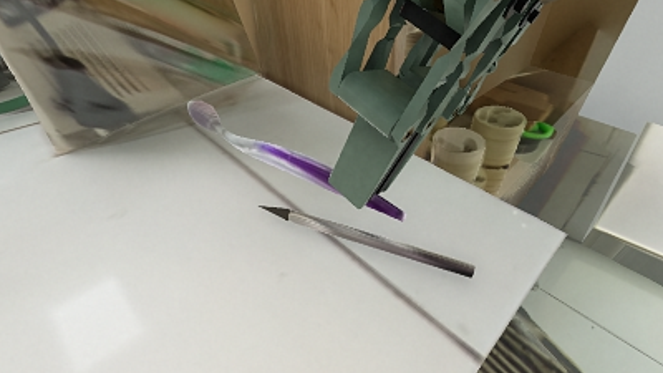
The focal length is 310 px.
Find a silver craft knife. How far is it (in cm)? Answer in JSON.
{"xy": [451, 264], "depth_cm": 17.8}
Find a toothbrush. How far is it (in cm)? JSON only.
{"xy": [279, 153], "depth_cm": 18.6}
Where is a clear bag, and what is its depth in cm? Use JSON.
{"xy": [161, 24], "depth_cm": 25.2}
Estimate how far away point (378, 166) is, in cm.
13.8
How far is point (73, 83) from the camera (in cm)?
24.3
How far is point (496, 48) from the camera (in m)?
0.125
